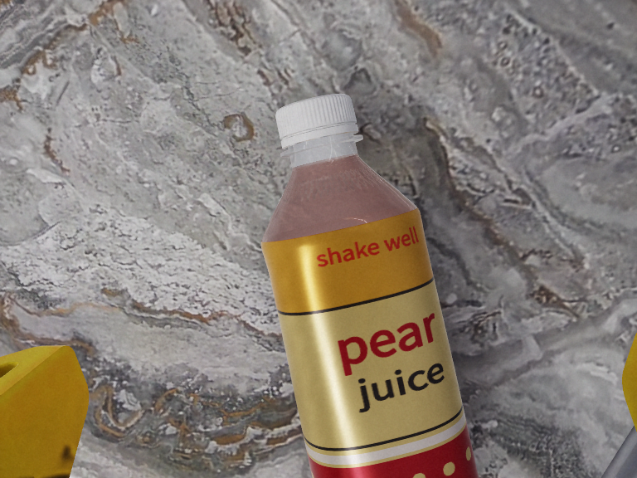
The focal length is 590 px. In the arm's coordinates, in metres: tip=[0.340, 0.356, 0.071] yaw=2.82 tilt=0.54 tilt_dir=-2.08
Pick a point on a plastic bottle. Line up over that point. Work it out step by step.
Plastic bottle: at (338, 268)
Spot straight below the gripper: (310, 279)
Error right in the picture ≈ 0.010 m
Error up in the picture ≈ 0.003 m
Picture right, in the arm's axes = (cos(yaw), sin(yaw)) = (cos(2.82), sin(2.82)) = (-0.949, 0.316)
Picture up, in the arm's axes = (-sin(yaw), cos(yaw)) = (-0.316, -0.949)
Move = error right × picture right + error up × picture up = 0.010 × (-0.949, 0.316) + 0.003 × (-0.316, -0.949) = (-0.010, 0.000) m
Goal = tip + move = (0.340, 0.356) + (-0.010, 0.000) = (0.330, 0.356) m
Distance to move = √((-0.010)² + 0.000²) = 0.010 m
Already lined up (within 0.02 m)? 0.010 < 0.02, so yes
